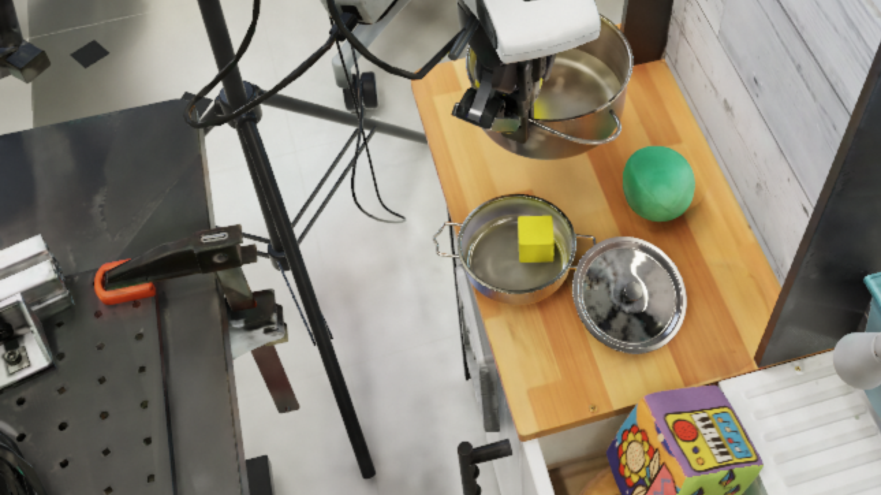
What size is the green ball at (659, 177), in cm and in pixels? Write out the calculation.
Actual span ≈ 6.4 cm
Edges: (659, 146), (659, 221)
Span in the image = 221 - 146 = 75 px
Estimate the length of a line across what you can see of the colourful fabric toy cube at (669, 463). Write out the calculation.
Actual span ≈ 10.7 cm
Edges: (618, 489), (744, 427)
Span in the image = sqrt((744 - 618)^2 + (489 - 427)^2) = 140 px
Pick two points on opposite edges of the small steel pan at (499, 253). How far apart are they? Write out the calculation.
Actual span ≈ 9.8 cm
Edges: (475, 209), (560, 285)
Span in the image = sqrt((560 - 475)^2 + (285 - 209)^2) = 114 px
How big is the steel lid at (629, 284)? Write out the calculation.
Actual span ≈ 9.8 cm
Edges: (629, 236), (629, 354)
Span in the image = 354 - 236 = 118 px
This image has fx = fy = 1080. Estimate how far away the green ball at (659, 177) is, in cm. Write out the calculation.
Depth = focal length * actual span / span in the image = 1080 * 6.4 / 75 = 92.2 cm
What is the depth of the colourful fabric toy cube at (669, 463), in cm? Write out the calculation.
Depth = focal length * actual span / span in the image = 1080 * 10.7 / 140 = 82.5 cm
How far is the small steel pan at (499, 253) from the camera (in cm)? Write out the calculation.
Depth = focal length * actual span / span in the image = 1080 * 9.8 / 114 = 92.8 cm
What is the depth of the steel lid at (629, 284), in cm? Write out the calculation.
Depth = focal length * actual span / span in the image = 1080 * 9.8 / 118 = 89.7 cm
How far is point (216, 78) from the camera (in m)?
0.739
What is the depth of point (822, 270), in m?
0.768
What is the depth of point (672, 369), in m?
0.866
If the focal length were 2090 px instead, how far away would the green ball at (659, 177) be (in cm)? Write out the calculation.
Depth = focal length * actual span / span in the image = 2090 * 6.4 / 75 = 178.3 cm
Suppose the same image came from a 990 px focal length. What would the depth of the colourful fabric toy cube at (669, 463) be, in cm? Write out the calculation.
Depth = focal length * actual span / span in the image = 990 * 10.7 / 140 = 75.7 cm
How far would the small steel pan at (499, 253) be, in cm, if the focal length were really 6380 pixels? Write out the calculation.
Depth = focal length * actual span / span in the image = 6380 * 9.8 / 114 = 548.5 cm
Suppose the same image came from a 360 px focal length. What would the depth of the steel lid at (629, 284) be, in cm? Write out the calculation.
Depth = focal length * actual span / span in the image = 360 * 9.8 / 118 = 29.9 cm
